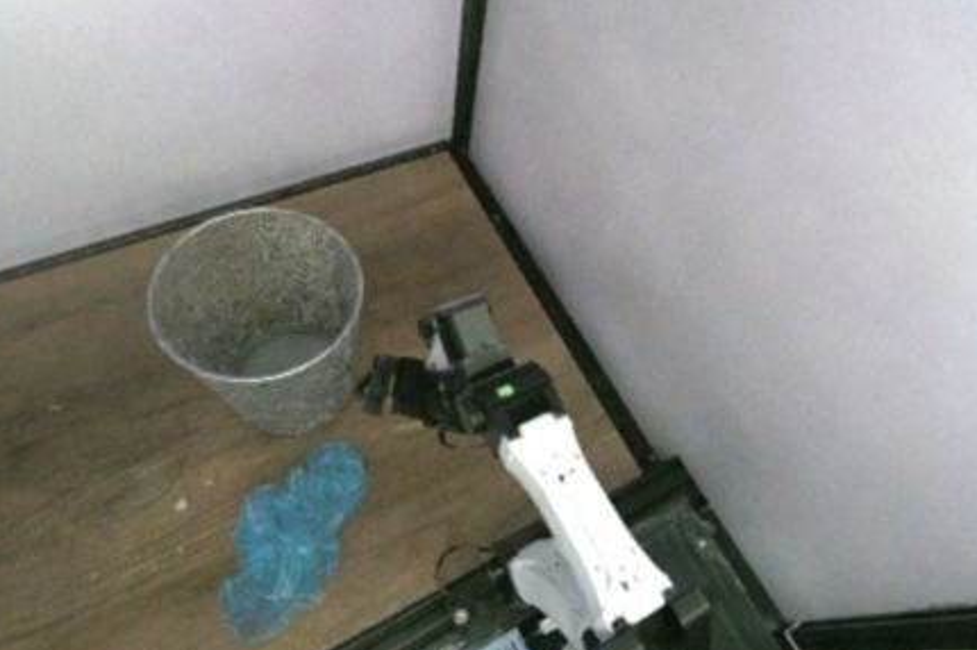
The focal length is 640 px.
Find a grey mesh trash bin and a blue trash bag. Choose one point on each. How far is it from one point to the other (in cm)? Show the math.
Grey mesh trash bin: pixel (319, 360), depth ≈ 72.0 cm
Blue trash bag: pixel (301, 557), depth ≈ 78.5 cm
Offset across the image ≈ 24.9 cm
Depth offset = 78.5 - 72.0 = 6.5 cm
Total distance = √(offset across the image² + depth offset²) = √(24.9² + 6.5²) = 25.7 cm
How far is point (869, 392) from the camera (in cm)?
63.4
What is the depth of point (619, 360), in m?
1.074
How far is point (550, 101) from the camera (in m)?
0.961
